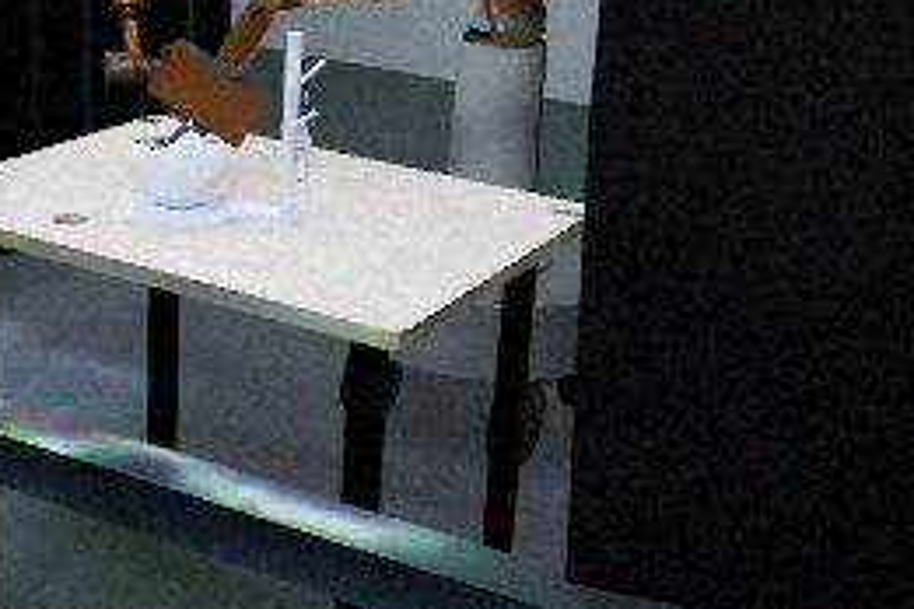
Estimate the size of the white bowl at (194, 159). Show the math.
Physical span ≈ 13.4 cm
Opposite edges: (129, 168), (231, 168)
Span in pixels = 231 - 129 = 102 px
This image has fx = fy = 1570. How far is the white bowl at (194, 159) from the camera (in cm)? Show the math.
Distance from the camera = focal length · physical span / span in pixels = 1570 · 13.4 / 102 = 206.3 cm
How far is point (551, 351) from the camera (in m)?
2.792
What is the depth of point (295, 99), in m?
2.064
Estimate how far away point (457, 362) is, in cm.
278.0
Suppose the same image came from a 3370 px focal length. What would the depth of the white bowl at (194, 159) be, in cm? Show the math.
Distance from the camera = focal length · physical span / span in pixels = 3370 · 13.4 / 102 = 442.7 cm
